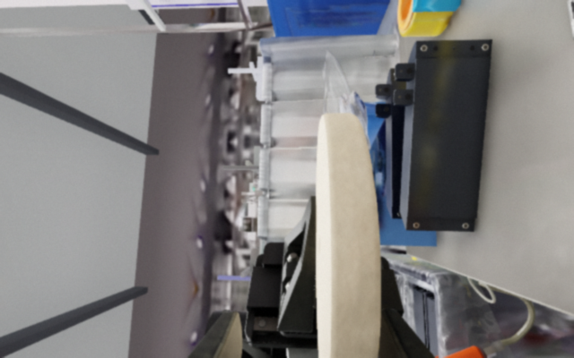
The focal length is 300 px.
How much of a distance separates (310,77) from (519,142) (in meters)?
0.502

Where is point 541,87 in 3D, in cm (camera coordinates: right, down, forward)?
(21.9, -7.9, 25.6)

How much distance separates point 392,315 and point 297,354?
126 millimetres

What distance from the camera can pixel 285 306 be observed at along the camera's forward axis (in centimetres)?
17.1

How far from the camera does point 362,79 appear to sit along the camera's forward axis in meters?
0.678

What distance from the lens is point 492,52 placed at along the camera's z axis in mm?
323

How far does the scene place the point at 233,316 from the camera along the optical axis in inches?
3.56

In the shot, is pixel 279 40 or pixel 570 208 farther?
pixel 279 40

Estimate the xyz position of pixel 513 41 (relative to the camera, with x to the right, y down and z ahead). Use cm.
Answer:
(22.1, -13.5, 29.1)

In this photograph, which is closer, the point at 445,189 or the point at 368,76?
the point at 445,189

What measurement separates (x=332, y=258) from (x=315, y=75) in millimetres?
694

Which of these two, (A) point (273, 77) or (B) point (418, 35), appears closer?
(B) point (418, 35)

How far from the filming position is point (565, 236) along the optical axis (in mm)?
231

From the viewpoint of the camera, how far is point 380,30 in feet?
2.702

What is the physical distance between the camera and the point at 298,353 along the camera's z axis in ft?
0.621

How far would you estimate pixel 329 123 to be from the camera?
0.090m

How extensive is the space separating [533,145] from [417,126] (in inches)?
4.21
